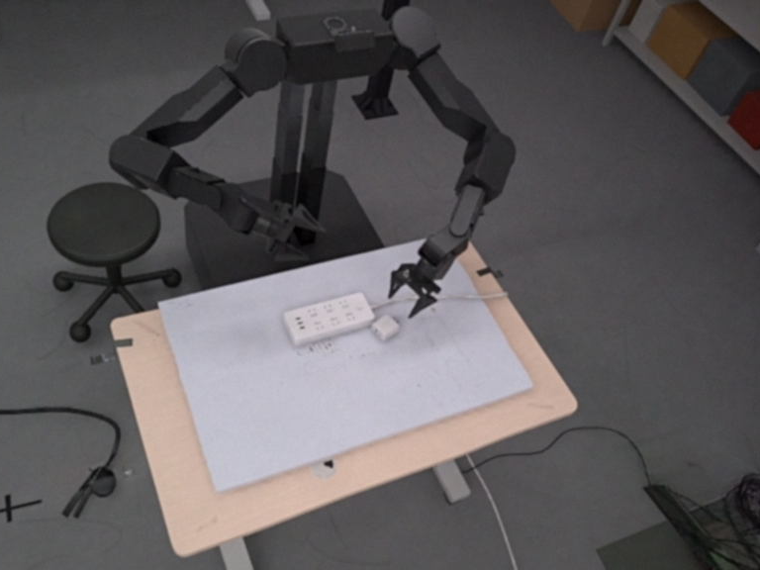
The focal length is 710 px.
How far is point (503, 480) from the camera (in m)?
2.244
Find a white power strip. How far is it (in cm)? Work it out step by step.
Pixel: (345, 320)
Edge pixels: (287, 330), (373, 305)
Size in the image = √((373 - 287)² + (330 - 305)²) = 90 px
Physical size ≈ 23.3 cm
Depth = focal length × physical size / size in the image = 710 × 23.3 / 90 = 183.8 cm
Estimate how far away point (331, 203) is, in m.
2.543
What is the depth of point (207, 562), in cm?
196.1
